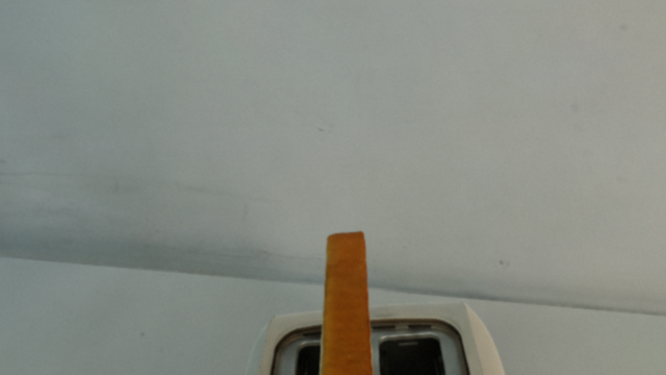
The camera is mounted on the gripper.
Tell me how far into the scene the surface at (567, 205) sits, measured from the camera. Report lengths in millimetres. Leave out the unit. 410
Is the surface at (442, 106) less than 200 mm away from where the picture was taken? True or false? false
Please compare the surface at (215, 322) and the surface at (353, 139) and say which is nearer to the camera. surface at (353, 139)
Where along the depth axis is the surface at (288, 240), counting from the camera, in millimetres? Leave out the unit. 522
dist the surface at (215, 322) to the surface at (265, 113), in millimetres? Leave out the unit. 222
